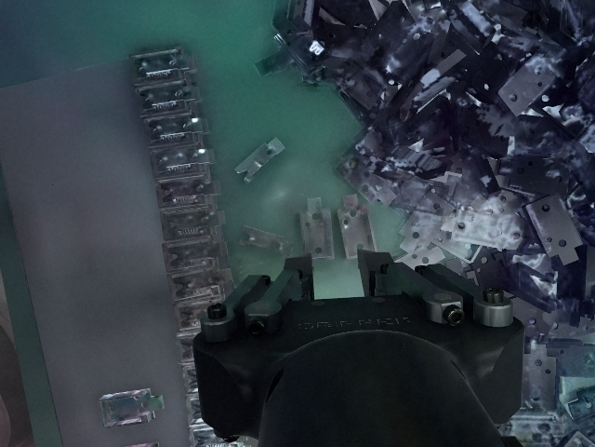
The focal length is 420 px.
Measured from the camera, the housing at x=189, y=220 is 256 mm away.
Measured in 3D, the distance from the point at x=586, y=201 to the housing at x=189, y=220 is 228 mm.
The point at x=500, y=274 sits 254 mm from the camera.
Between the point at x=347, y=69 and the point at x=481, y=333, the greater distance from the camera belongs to the point at x=347, y=69.
